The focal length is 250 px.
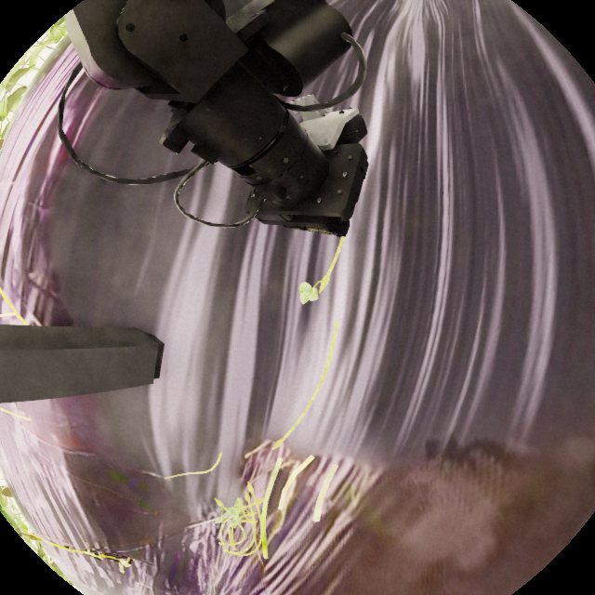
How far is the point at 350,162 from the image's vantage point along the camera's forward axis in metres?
0.17

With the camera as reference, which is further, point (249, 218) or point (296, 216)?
point (296, 216)

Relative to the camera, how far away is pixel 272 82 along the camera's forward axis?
119mm

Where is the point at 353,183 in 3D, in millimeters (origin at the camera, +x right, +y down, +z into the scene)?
(39, -80, 162)

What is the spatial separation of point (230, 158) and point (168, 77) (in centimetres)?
7.2

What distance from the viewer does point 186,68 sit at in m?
0.06

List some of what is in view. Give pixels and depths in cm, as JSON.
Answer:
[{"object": "small plant", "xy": [305, 288], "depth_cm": 27.4}]

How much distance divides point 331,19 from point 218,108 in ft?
0.32

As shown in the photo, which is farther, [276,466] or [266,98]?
[276,466]

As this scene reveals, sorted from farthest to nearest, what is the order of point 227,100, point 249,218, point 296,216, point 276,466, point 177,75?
point 276,466
point 296,216
point 249,218
point 227,100
point 177,75

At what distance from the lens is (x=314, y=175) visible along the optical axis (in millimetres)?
163

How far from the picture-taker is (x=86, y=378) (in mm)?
141

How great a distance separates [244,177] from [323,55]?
0.327ft

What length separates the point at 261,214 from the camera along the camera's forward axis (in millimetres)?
209

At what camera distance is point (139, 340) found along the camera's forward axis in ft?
0.64

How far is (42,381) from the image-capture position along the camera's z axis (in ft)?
0.35

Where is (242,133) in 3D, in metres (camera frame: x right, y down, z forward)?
(-0.030, -0.090, 0.116)

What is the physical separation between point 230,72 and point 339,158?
10.6cm
